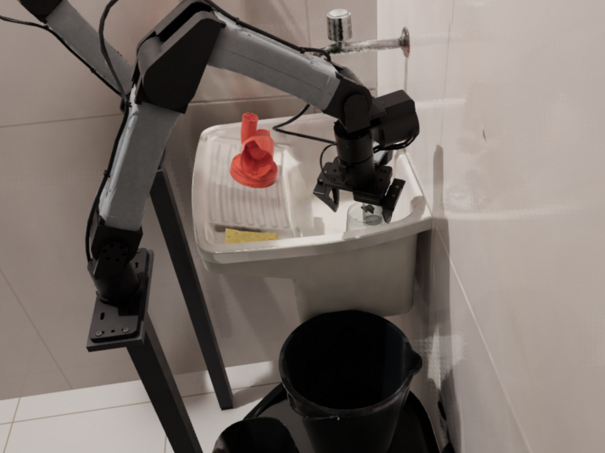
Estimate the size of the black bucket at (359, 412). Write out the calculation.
Actual size ~ 30.7 cm
Opposite edges: (313, 449), (370, 312)
Size in the image = sqrt((370 - 313)**2 + (449 - 312)**2) = 148 px
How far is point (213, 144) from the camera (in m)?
1.360
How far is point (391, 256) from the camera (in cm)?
114.6
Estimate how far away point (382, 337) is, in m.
1.230
